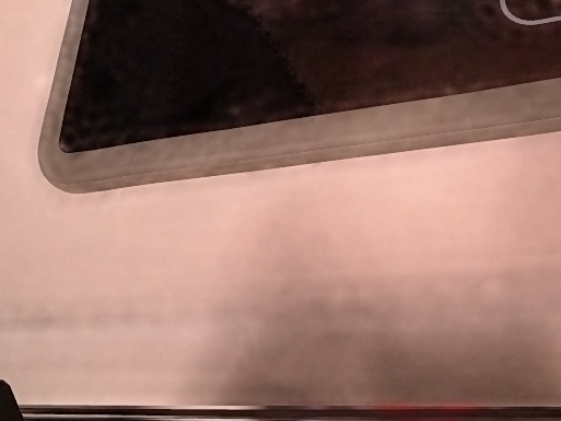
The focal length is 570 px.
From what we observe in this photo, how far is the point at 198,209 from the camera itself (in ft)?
0.390

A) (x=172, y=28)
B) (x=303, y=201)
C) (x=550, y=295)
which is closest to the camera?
(x=550, y=295)

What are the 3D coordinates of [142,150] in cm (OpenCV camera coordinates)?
(-2.9, -1.3, 12.4)

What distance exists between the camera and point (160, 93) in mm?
128

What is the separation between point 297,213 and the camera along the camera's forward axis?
0.359 feet

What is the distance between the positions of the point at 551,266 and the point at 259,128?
0.059m

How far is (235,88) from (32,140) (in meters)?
0.059

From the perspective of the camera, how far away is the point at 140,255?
0.121m

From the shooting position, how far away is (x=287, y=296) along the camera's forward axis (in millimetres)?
105

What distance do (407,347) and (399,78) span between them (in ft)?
0.160

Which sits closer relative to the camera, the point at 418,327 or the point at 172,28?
the point at 418,327

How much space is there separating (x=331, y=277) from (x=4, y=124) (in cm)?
10.0

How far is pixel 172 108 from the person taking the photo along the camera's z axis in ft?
0.412

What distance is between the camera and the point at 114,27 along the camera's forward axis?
0.467 ft

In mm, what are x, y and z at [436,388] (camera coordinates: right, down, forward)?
(24, 28, 89)

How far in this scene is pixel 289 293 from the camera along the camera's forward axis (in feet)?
0.343

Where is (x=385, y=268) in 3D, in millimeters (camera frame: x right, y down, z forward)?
(18, 10, 99)

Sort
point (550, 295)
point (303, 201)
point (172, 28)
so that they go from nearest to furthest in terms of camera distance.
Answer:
point (550, 295) → point (303, 201) → point (172, 28)

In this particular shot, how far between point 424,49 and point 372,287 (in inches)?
1.79

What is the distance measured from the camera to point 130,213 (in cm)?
12.6

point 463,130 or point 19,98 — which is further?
point 19,98

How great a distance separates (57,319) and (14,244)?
2.4 centimetres

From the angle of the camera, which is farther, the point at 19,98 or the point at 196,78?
the point at 19,98
